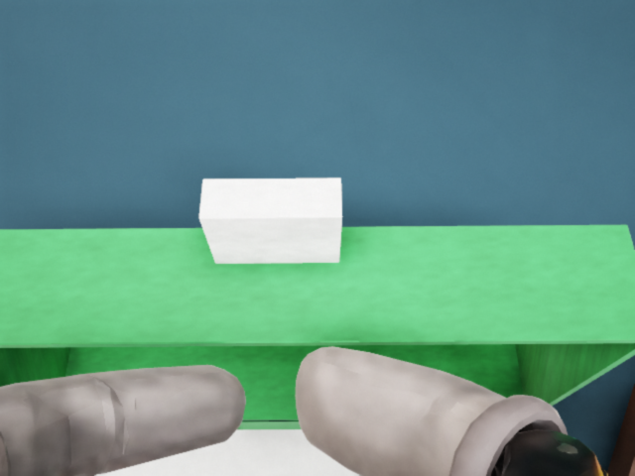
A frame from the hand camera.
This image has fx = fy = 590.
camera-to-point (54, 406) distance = 9 cm
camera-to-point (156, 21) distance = 24 cm
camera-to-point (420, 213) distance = 23 cm
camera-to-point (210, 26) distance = 24 cm
